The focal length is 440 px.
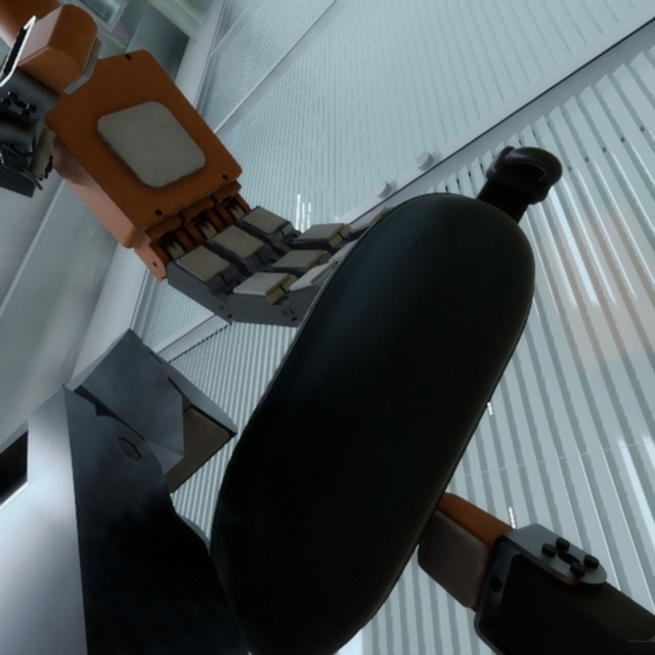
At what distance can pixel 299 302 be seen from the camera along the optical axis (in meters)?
0.267

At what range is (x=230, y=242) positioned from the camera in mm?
347

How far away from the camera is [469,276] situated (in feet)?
0.411

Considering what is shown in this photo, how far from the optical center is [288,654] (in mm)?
126

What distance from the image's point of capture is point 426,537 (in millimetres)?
157

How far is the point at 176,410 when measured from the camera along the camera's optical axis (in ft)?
0.346

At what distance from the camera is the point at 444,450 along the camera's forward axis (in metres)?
0.128

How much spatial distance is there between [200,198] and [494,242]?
28.1cm

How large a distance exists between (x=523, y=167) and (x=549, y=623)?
0.135 metres

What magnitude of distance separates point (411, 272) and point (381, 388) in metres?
0.035

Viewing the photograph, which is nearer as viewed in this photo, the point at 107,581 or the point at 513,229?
the point at 107,581

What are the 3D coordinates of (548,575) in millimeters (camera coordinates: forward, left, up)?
(126, -64, -72)

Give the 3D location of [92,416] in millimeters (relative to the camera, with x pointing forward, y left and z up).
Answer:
(67, 36, -14)

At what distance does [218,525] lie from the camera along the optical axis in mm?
144

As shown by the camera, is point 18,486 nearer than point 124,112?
Yes

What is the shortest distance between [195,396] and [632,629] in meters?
0.134

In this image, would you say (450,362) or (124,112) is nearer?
(450,362)

